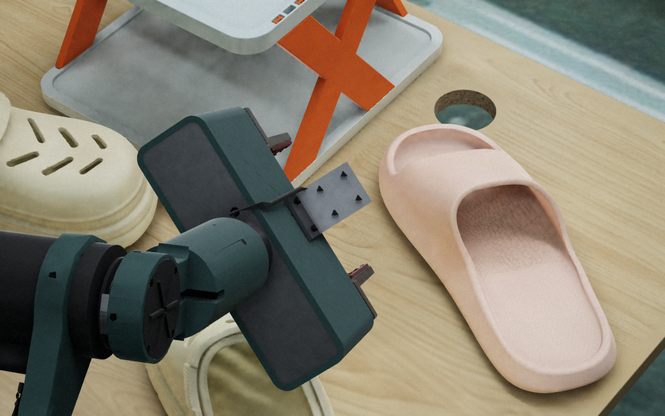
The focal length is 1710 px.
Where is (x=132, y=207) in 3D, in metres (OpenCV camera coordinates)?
(-0.147, -0.001, 1.256)

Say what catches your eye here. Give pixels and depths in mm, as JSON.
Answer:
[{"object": "pink slide", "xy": [520, 236], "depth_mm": 1259}]

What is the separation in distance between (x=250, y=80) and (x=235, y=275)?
0.579 metres

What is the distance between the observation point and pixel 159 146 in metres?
0.921

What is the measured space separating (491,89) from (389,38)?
0.326ft

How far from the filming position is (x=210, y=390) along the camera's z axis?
1.159 m

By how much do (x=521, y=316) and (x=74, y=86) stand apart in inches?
17.17

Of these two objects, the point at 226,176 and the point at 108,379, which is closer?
the point at 226,176

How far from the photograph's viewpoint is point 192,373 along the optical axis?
1081 millimetres

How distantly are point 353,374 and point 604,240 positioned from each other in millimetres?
230

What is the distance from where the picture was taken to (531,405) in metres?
1.179

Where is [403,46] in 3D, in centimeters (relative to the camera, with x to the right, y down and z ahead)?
(6.0, -13.6, 143.3)

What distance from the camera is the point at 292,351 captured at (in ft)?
3.014

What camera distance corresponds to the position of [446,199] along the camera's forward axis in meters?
1.216

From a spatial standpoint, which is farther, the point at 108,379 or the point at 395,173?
the point at 395,173

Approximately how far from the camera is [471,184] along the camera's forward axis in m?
1.212

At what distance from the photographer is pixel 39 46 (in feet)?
4.775

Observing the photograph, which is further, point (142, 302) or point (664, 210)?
point (664, 210)
